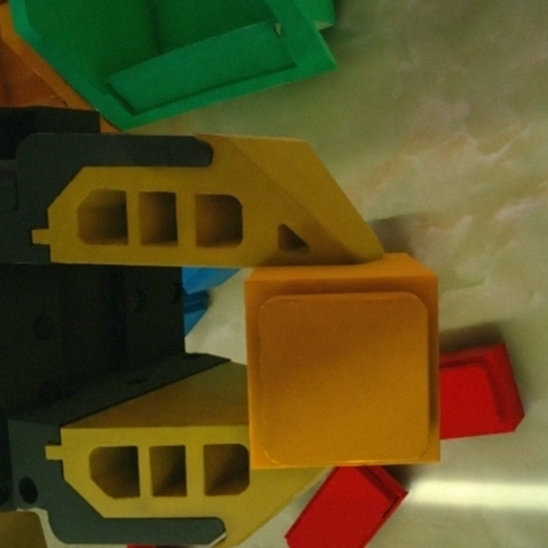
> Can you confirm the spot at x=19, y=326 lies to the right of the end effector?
nope
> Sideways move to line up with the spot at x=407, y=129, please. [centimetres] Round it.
right 4 centimetres
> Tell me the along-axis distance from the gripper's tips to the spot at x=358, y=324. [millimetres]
~22 millimetres
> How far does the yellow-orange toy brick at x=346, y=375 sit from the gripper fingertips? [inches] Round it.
~1 inch
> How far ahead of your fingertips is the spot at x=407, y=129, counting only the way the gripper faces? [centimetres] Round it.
~22 centimetres
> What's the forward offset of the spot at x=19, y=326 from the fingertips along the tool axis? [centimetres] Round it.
~6 centimetres
